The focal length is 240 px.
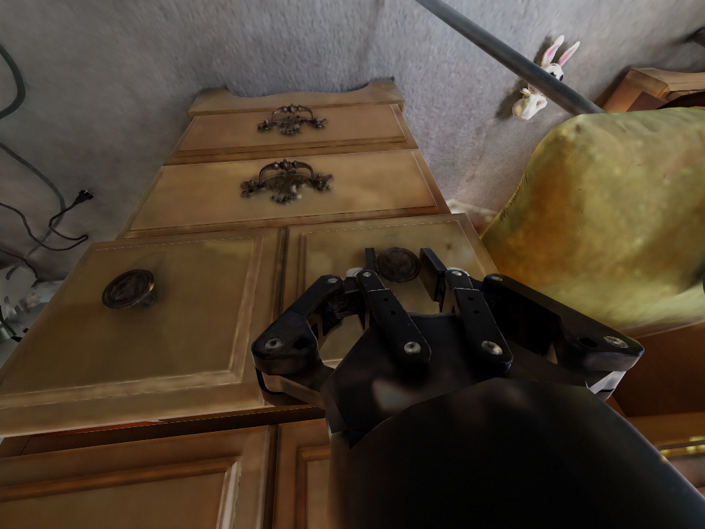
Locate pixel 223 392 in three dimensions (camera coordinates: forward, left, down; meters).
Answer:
(0.144, 0.079, 0.078)

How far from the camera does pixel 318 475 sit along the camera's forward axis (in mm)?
132

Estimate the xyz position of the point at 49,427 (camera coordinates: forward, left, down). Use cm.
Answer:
(13.7, 17.6, 9.4)

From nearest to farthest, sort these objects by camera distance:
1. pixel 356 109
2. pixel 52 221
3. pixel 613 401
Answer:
pixel 356 109, pixel 613 401, pixel 52 221

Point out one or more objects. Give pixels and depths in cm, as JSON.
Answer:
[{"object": "white toy rabbit", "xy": [520, 109], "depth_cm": 51.5}, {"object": "chair", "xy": [520, 65], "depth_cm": 26.5}]

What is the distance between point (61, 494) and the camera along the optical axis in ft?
0.42

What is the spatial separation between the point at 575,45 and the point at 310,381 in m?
0.74

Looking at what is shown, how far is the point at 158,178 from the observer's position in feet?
1.00

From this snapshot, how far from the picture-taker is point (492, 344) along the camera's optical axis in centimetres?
7.7

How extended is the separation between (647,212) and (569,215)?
35mm

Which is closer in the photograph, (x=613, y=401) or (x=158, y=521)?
(x=158, y=521)

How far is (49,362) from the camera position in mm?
151

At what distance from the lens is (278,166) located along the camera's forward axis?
0.904 feet

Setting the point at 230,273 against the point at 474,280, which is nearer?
the point at 474,280

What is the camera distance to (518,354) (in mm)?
82

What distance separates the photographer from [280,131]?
1.165 ft

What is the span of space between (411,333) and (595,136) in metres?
0.15

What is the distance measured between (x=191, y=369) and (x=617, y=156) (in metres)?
0.27
